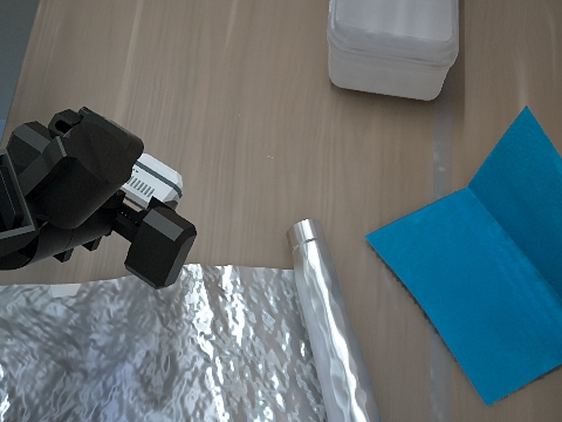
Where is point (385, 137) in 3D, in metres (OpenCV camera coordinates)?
(0.116, -0.081, 1.310)

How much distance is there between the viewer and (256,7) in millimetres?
1383

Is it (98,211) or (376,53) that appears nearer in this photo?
(98,211)

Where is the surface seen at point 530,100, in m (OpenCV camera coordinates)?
(0.289, -0.128, 1.366)

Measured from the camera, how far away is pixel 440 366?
1.173 meters

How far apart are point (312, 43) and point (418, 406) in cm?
45.0

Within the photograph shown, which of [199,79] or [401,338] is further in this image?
[199,79]

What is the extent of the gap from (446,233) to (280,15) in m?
0.334

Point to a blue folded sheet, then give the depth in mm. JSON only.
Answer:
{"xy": [485, 307], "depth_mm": 1208}

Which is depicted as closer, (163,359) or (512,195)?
(163,359)

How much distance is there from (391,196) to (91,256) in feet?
1.065

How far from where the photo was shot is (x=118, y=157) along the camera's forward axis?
0.899 m

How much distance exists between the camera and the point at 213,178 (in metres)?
1.252

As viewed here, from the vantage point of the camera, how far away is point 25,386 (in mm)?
1090

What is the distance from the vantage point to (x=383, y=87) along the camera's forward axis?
1.324m

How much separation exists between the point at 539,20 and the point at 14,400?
771 mm

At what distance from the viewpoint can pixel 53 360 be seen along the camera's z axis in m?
1.106

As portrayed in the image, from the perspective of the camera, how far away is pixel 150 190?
1.079 m
